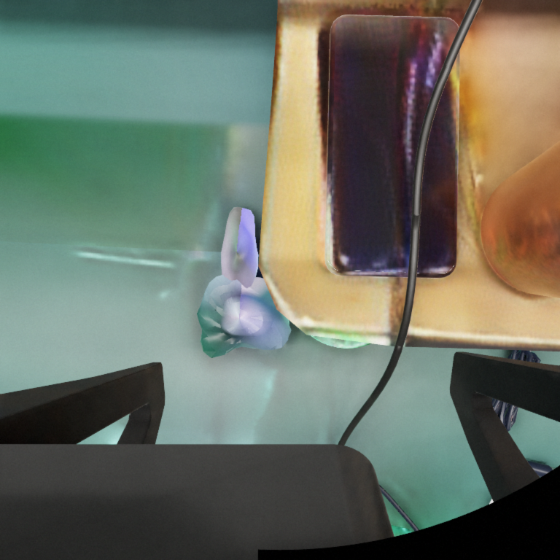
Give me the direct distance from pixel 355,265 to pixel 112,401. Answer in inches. 6.4 in.
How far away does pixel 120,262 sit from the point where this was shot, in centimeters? 31.9 cm.
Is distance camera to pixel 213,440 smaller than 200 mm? No.
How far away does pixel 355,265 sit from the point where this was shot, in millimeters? 235 mm.
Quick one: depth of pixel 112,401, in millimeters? 98 mm.
